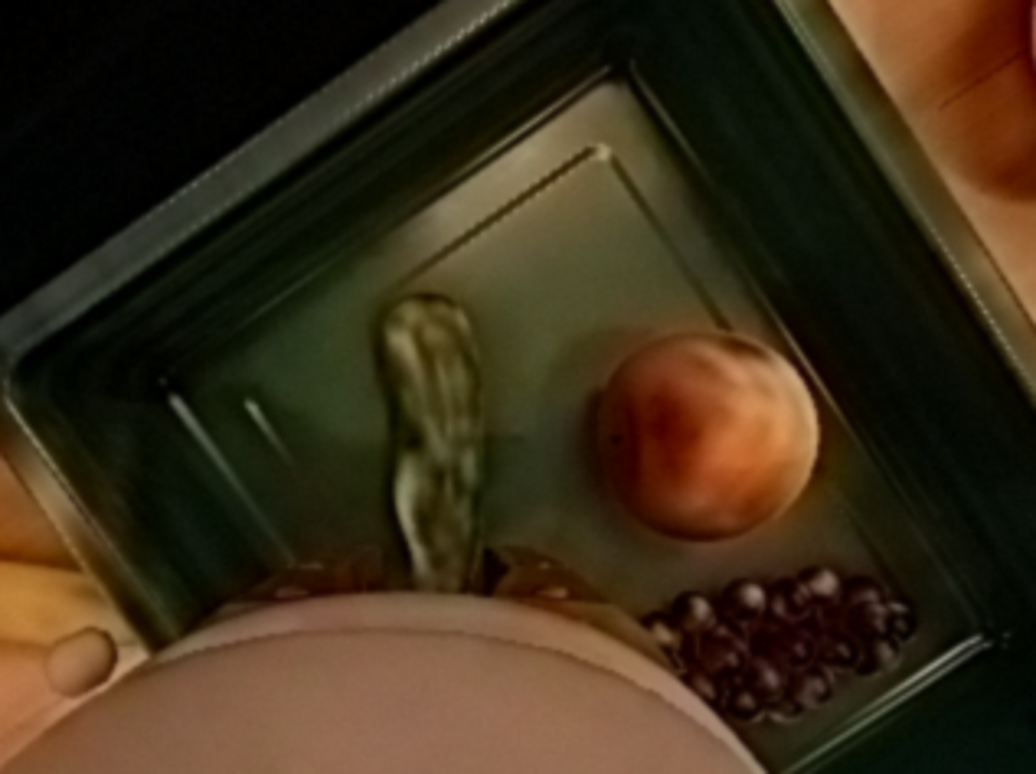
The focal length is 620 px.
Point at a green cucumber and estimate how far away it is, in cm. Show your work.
Position in the image: (423, 468)
Edge pixels: (399, 446), (482, 438)
Apparent span = √((482 - 399)² + (446 - 438)²) = 83 px
True span ≈ 3.1 cm
Depth = focal length · true span / apparent span = 620 · 3.1 / 83 = 23.2 cm
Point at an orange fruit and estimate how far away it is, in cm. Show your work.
Position in the image: (671, 458)
Edge pixels: (598, 435), (817, 435)
Apparent span = 817 - 598 = 219 px
True span ≈ 7.0 cm
Depth = focal length · true span / apparent span = 620 · 7.0 / 219 = 19.8 cm
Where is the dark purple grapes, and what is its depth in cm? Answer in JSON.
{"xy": [857, 628], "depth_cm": 23.8}
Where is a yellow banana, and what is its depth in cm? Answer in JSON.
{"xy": [8, 615], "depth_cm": 23.8}
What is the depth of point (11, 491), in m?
0.264
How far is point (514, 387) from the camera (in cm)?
25.7
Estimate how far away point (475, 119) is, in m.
0.233
